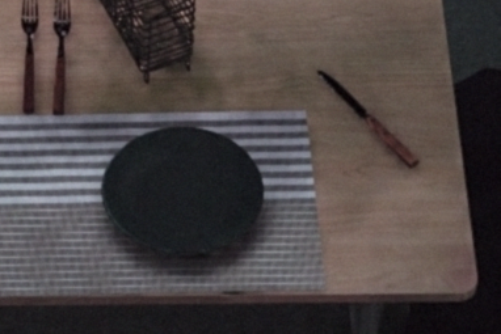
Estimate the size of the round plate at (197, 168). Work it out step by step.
True size ≈ 21.2 cm
Opposite edges: (101, 191), (263, 191)
Size in pixels = 263 - 101 = 162 px
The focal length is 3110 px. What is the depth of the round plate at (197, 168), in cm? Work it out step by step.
Depth = focal length × true size / size in pixels = 3110 × 21.2 / 162 = 407.0 cm
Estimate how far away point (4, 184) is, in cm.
410.7
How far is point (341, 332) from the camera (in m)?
4.701
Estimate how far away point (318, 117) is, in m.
4.191
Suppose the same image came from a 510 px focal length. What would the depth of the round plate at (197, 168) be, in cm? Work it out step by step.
Depth = focal length × true size / size in pixels = 510 × 21.2 / 162 = 66.7 cm
